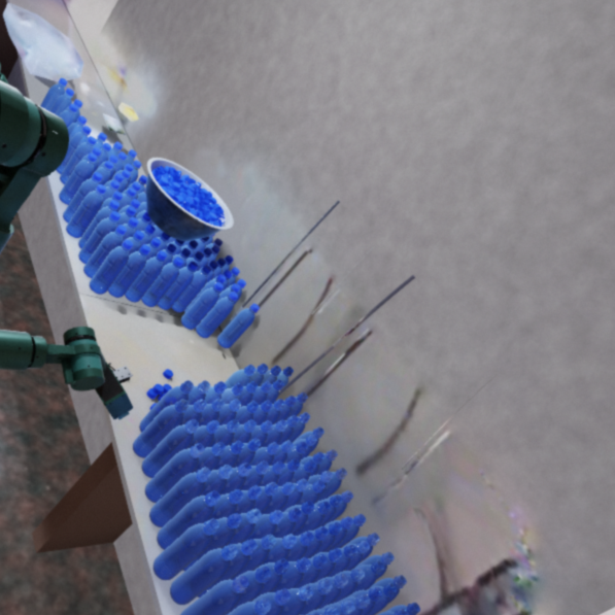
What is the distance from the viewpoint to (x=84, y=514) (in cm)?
207.3

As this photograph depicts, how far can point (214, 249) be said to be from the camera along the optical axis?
6.984ft

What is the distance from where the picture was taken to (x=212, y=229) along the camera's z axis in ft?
6.326

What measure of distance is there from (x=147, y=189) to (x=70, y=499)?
110.0 cm

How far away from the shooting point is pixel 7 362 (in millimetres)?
869

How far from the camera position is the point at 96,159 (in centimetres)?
199.4

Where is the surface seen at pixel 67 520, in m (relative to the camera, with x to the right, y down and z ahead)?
(-0.849, 0.749, 2.049)

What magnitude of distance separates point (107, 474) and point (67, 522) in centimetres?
32.0

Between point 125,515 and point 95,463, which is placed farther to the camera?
point 125,515

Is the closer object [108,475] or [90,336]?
[90,336]

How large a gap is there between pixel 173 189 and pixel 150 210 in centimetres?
10.1

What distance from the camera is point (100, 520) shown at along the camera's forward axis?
85.38 inches

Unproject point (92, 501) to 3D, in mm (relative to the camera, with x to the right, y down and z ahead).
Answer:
(-749, 668, 2019)

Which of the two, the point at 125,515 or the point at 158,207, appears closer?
the point at 158,207

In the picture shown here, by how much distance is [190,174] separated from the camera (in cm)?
210.1

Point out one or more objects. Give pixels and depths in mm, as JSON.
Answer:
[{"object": "capped bottle", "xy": [230, 332], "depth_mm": 2055}]

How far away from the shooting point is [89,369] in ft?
3.114

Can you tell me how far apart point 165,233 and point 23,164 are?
129.1cm
